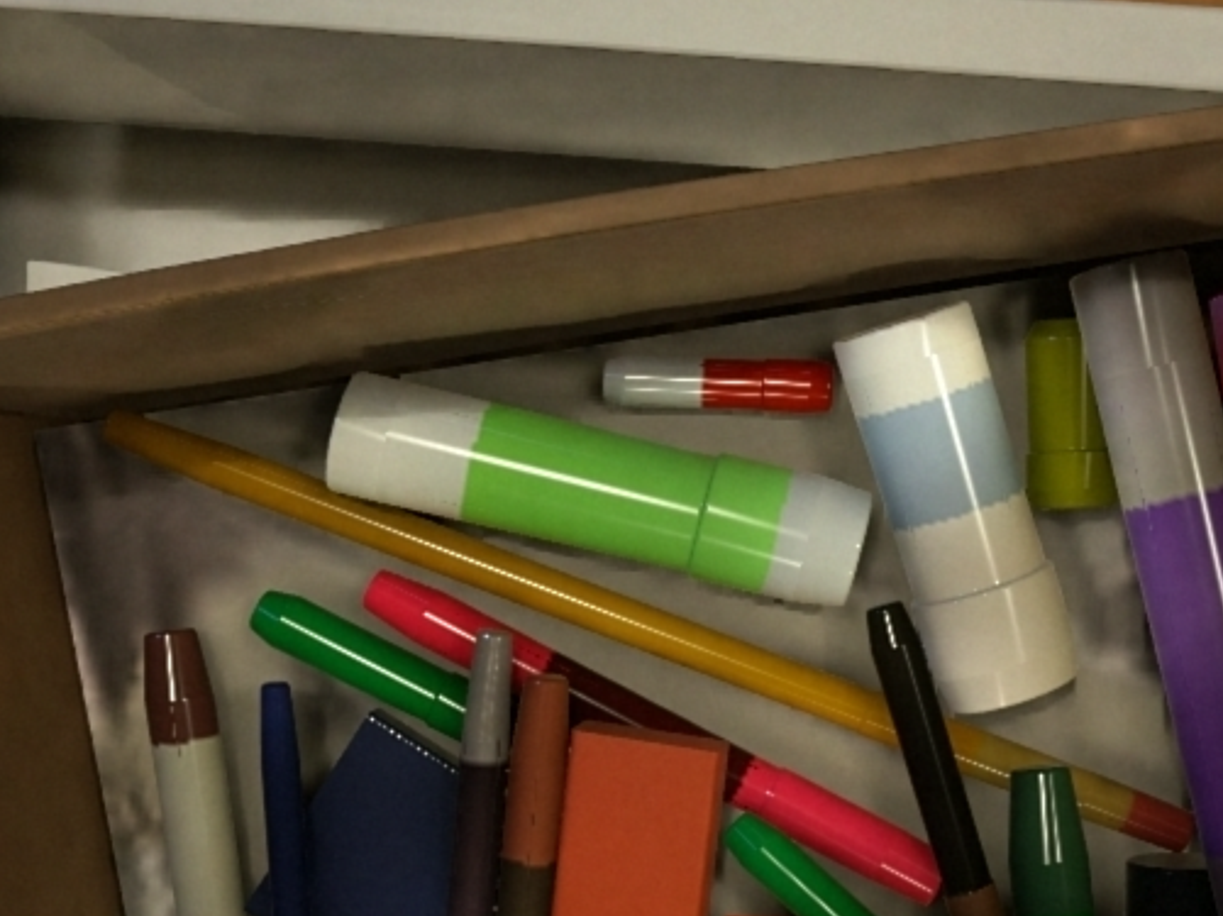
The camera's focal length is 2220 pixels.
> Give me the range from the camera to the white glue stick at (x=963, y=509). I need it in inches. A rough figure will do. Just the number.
12
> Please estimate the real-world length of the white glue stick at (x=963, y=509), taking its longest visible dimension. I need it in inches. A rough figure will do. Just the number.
2
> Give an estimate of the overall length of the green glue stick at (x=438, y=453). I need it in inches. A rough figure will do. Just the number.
3
